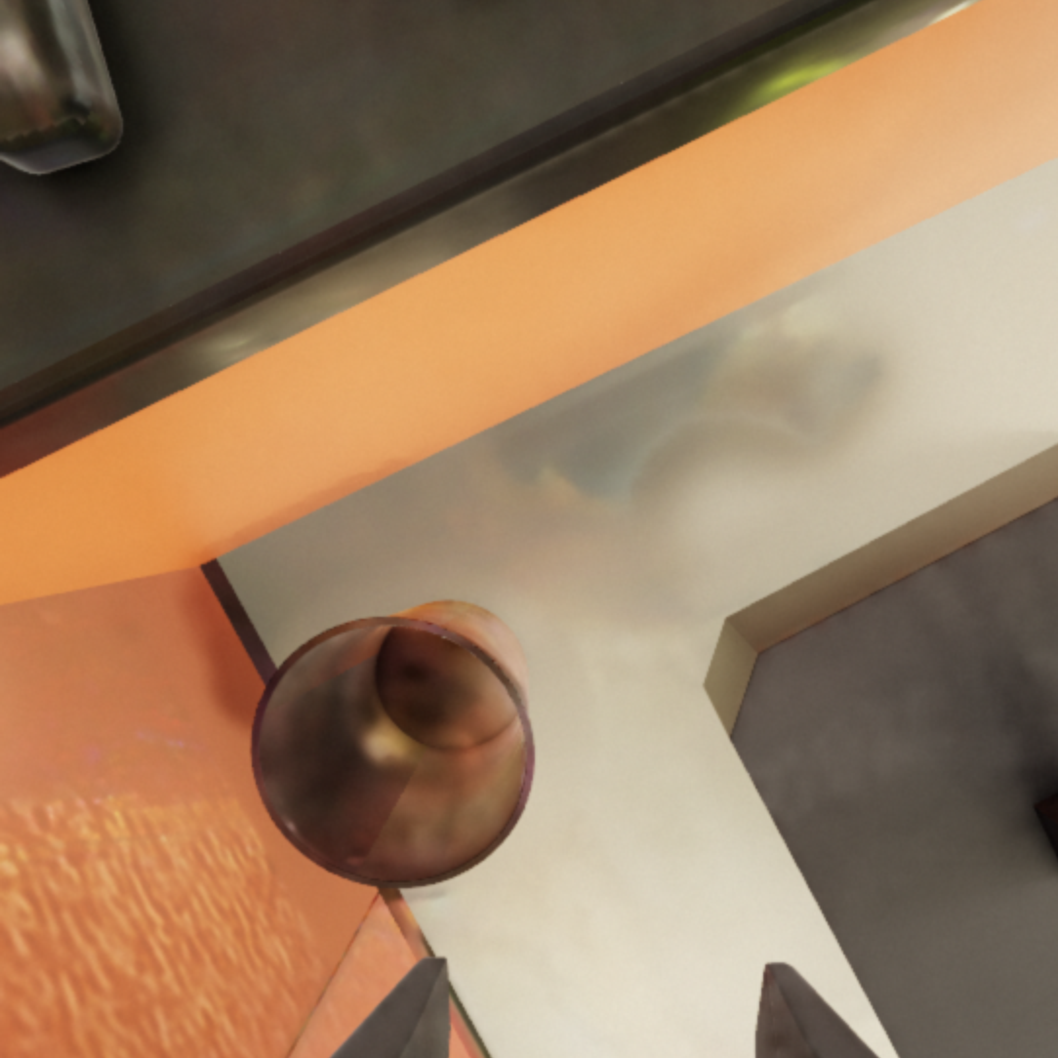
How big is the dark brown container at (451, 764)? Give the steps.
Actual size ≈ 27.2 cm
Edges: (366, 619), (429, 884)
Size in the image = √((429 - 366)² + (884 - 619)²) = 272 px
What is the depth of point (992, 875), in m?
0.795
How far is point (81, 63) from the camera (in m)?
0.166
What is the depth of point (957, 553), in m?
0.742
